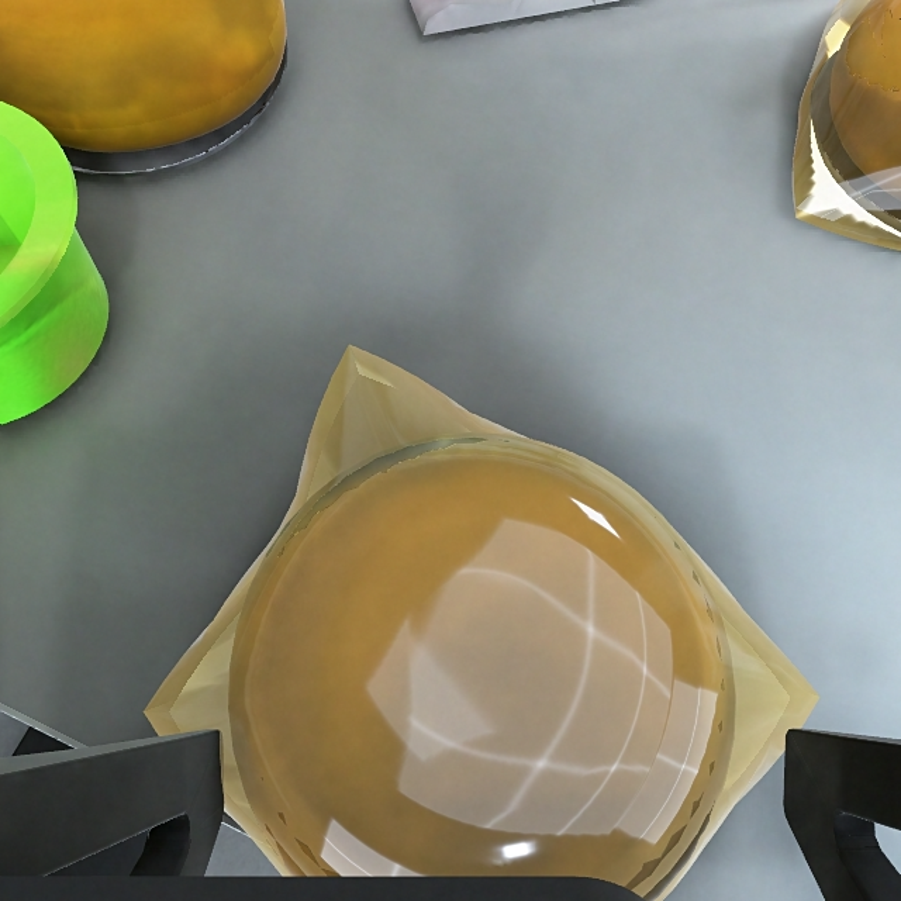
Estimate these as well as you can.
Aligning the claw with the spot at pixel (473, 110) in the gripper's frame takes 2 mm to the left and 142 mm up.
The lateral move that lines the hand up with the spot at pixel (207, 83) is 68 mm to the left.
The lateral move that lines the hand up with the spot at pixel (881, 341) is 96 mm to the right.
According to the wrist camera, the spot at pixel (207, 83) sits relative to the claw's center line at 137 mm up.
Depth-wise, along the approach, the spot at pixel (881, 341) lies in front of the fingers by 64 mm.
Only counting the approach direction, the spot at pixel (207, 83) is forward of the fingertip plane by 70 mm.
